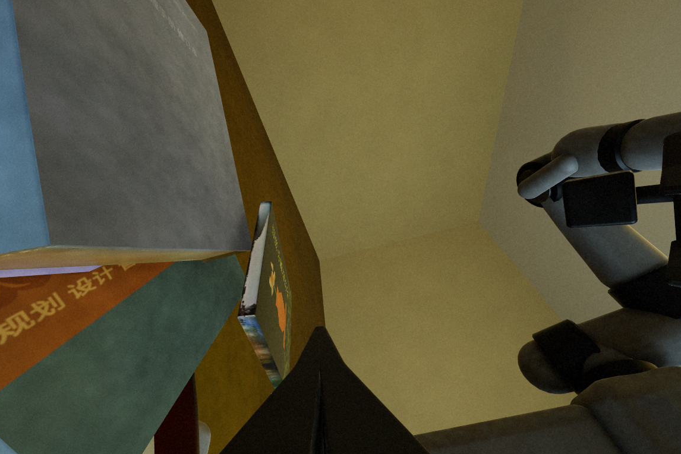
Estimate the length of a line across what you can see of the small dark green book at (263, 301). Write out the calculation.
True size ≈ 11.5 cm
Edge pixels: (262, 366), (267, 201)
Size in the image = √((267 − 262)² + (366 − 201)²) = 165 px
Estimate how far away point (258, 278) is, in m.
0.14
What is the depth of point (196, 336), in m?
0.17
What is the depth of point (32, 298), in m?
0.09
